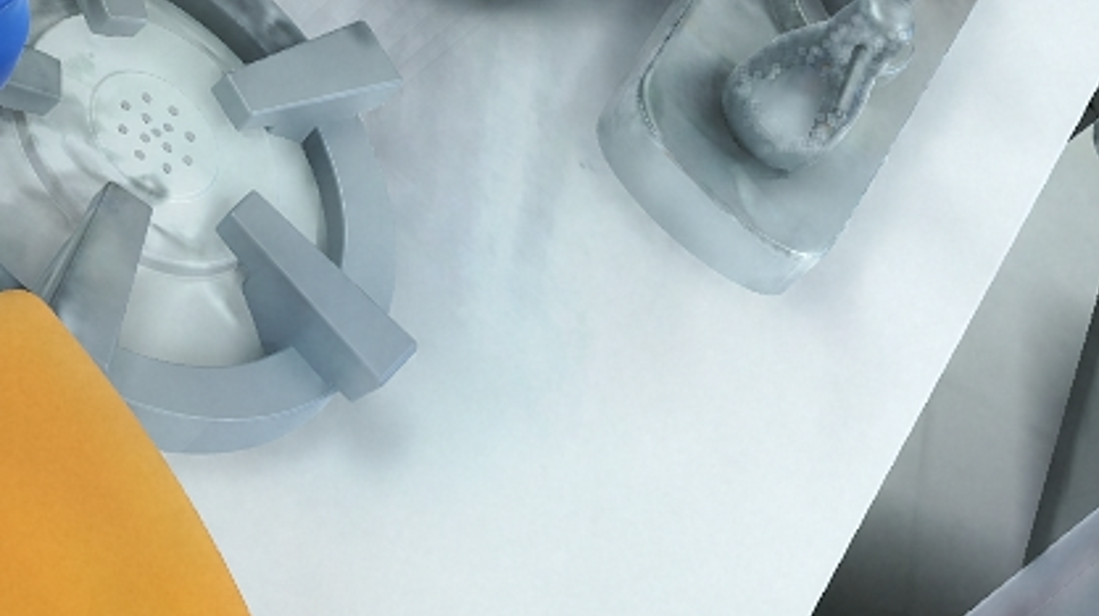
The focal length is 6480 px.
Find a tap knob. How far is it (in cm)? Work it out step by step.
Pixel: (768, 93)
Endpoints: (781, 34), (860, 112)
Size in pixels = sqrt((860 - 781)^2 + (112 - 34)^2) = 111 px
Real size: about 2.4 cm
Depth = focal length * real size / size in pixels = 6480 * 2.4 / 111 = 140.1 cm
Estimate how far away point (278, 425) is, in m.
1.30
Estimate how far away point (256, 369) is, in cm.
130.2
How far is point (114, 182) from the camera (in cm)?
129.0
